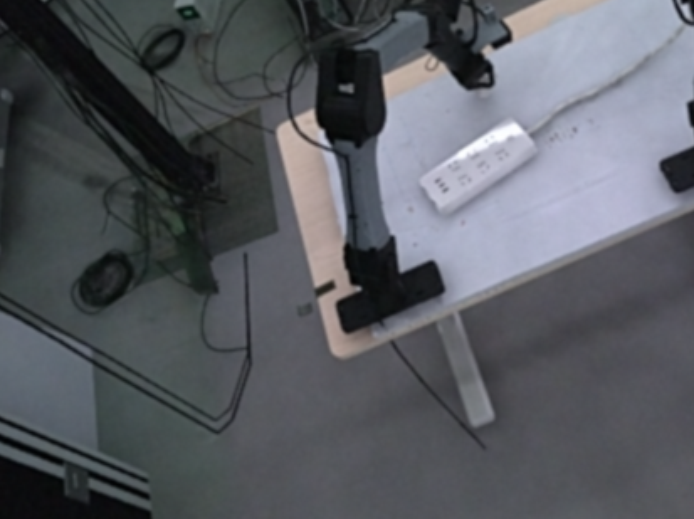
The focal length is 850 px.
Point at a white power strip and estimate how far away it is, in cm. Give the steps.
Position in the image: (483, 168)
Opposite edges: (431, 198), (532, 128)
Size in pixels = √((532 - 431)² + (198 - 128)²) = 123 px
Actual size ≈ 23.2 cm
Depth = focal length × actual size / size in pixels = 850 × 23.2 / 123 = 160.3 cm
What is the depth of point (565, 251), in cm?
147.3
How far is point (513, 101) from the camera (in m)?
1.66
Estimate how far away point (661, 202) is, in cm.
145.8
